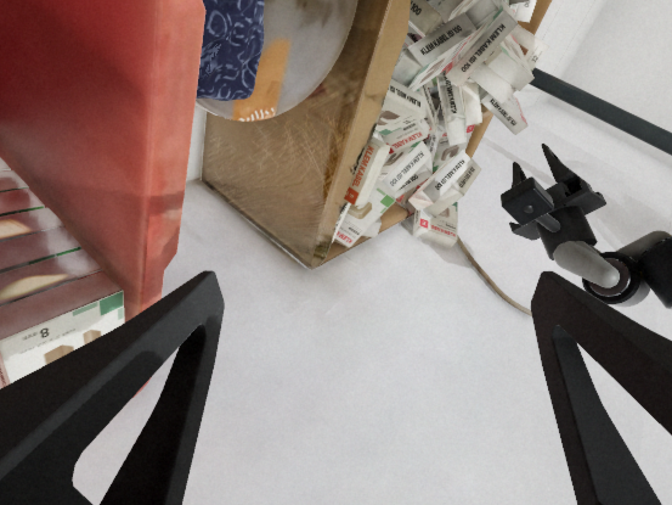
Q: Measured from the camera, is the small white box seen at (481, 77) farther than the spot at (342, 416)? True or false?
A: True
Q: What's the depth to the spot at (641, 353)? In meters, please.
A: Around 0.072 m
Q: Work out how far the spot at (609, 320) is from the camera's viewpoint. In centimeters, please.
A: Around 8.3 cm
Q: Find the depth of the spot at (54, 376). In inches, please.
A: Around 2.8 in
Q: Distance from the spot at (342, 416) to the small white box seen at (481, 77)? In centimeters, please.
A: Around 43.5 cm
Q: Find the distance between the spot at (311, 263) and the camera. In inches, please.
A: Around 19.8 in
